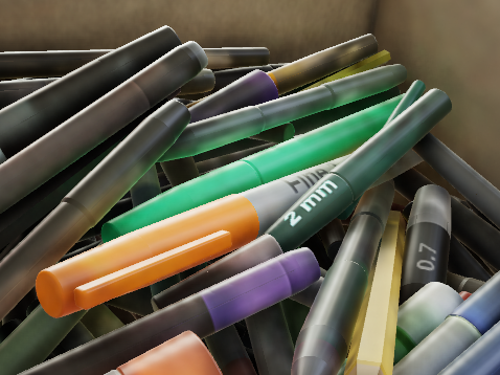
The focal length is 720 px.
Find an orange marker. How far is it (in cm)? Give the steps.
Location: (185, 235)
Edges: (187, 210), (207, 260)
Size in pixels = sqrt((207 - 187)**2 + (260 - 210)**2) = 54 px
True size ~ 1.2 cm
Depth = focal length * true size / size in pixels = 720 * 1.2 / 54 = 16.0 cm
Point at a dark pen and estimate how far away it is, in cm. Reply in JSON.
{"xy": [99, 120], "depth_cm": 17.1}
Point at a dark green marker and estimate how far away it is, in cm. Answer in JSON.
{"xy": [340, 196], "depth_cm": 17.9}
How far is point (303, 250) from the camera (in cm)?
15.8
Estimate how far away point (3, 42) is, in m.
0.196
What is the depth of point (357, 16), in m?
0.259
